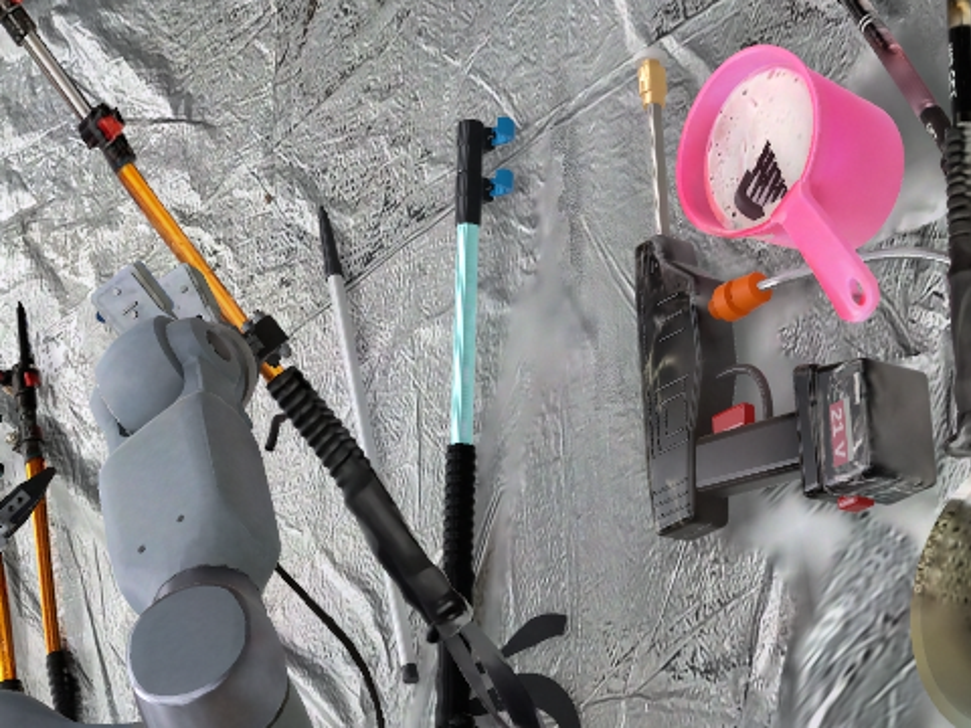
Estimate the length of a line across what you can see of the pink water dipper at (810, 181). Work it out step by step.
Actual size ≈ 16.8 cm
Endpoints: (692, 107), (881, 226)
Size in the image = sqrt((881 - 692)^2 + (226 - 107)^2) = 223 px
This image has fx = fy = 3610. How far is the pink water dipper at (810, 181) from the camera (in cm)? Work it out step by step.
Distance = focal length * actual size / size in the image = 3610 * 16.8 / 223 = 272.0 cm
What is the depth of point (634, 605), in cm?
278.2
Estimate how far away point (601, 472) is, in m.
2.842
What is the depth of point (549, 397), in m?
2.909
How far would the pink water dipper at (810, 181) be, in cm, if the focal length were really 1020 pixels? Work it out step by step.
Distance = focal length * actual size / size in the image = 1020 * 16.8 / 223 = 76.8 cm
